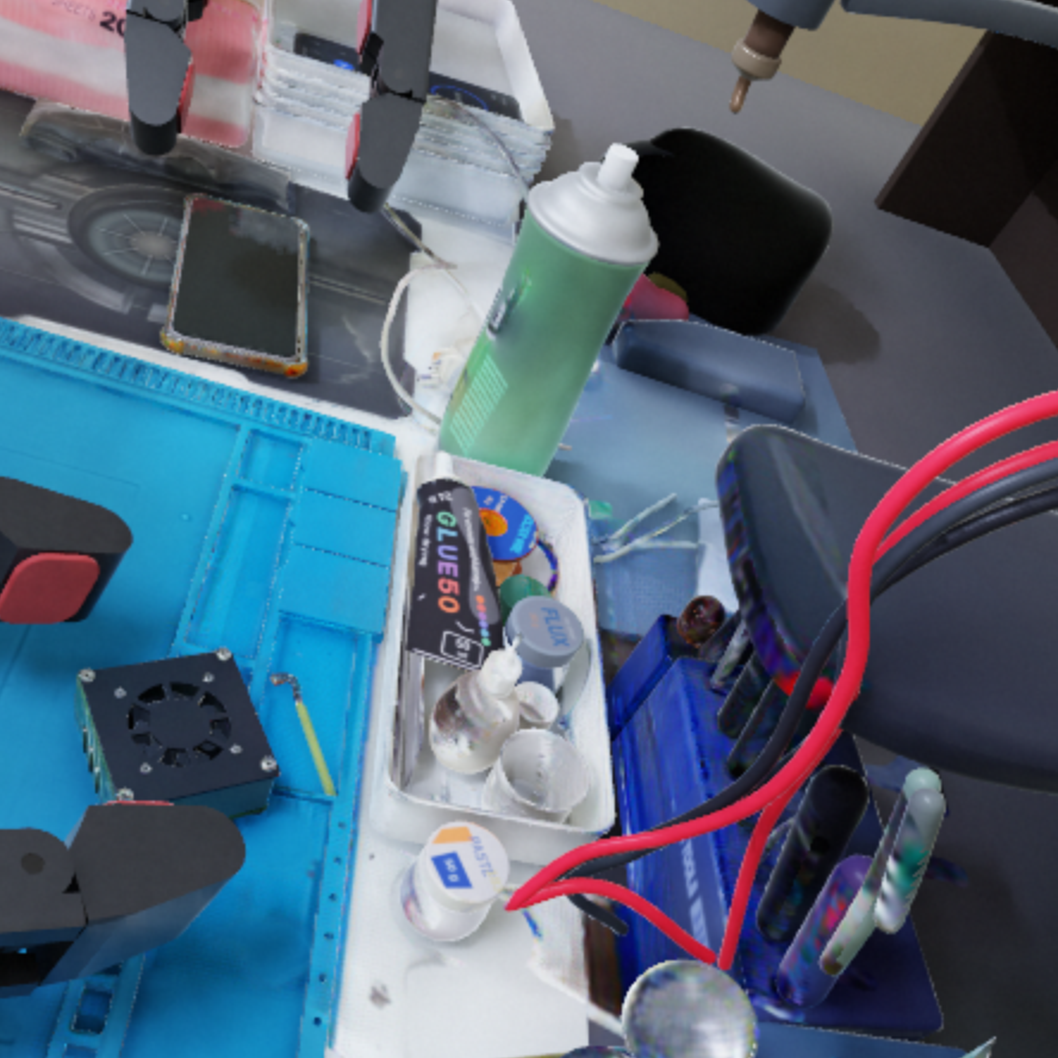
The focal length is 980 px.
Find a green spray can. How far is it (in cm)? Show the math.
Pixel: (537, 301)
Opposite edges: (500, 286), (609, 329)
Span in pixels = √((609 - 500)² + (329 - 286)²) = 117 px
Actual span ≈ 5.8 cm
Distance from the camera = focal length · actual span / span in pixels = 980 · 5.8 / 117 = 48.6 cm
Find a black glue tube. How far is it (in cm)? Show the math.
Pixel: (463, 630)
Opposite edges: (415, 561), (492, 567)
Span in pixels = √((492 - 415)² + (567 - 561)²) = 77 px
Actual span ≈ 3.8 cm
Distance from the camera = focal length · actual span / span in pixels = 980 · 3.8 / 77 = 48.4 cm
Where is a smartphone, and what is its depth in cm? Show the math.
Pixel: (234, 272)
Opposite edges: (179, 268), (300, 289)
Span in pixels = √((300 - 179)² + (289 - 268)²) = 123 px
Actual span ≈ 7.4 cm
Distance from the camera = focal length · actual span / span in pixels = 980 · 7.4 / 123 = 59.0 cm
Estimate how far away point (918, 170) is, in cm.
106.9
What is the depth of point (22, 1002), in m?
0.327
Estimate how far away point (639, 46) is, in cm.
121.1
